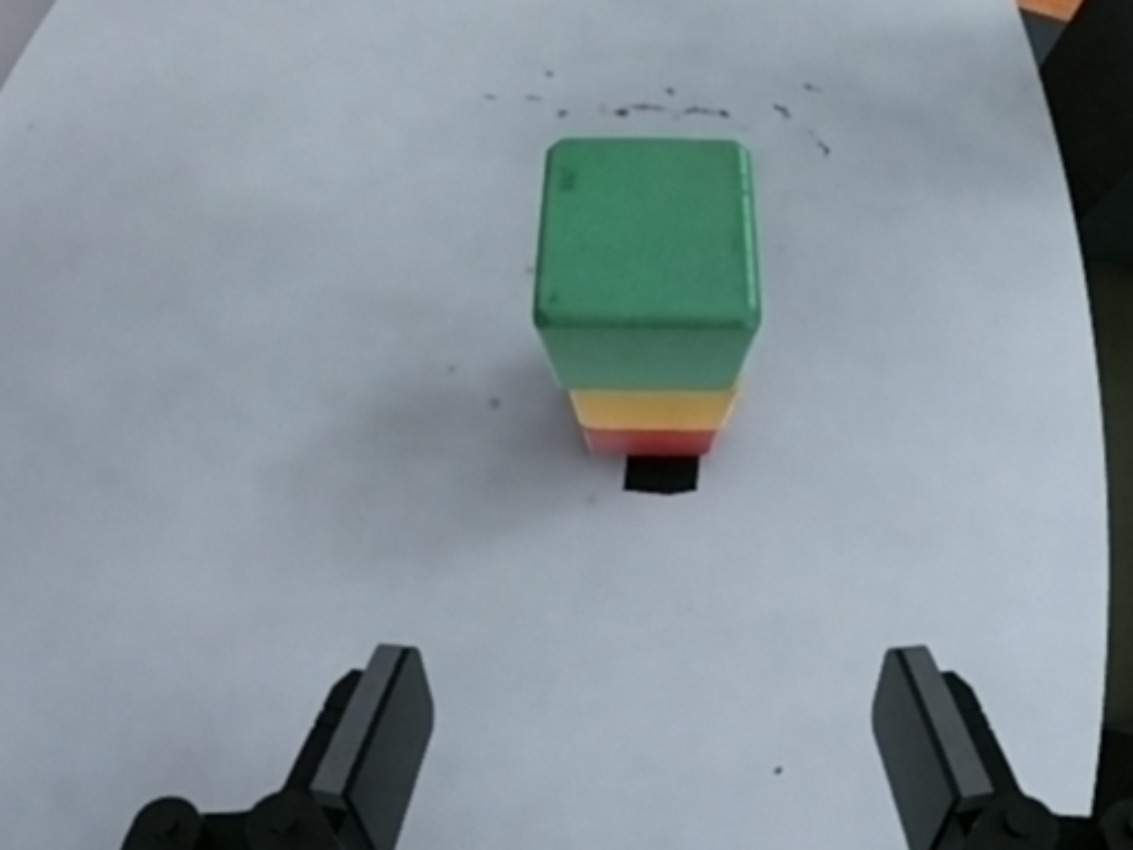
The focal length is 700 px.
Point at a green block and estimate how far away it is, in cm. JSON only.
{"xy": [625, 229], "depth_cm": 14.8}
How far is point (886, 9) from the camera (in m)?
0.364
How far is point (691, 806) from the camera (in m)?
0.235
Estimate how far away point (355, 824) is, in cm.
8.3
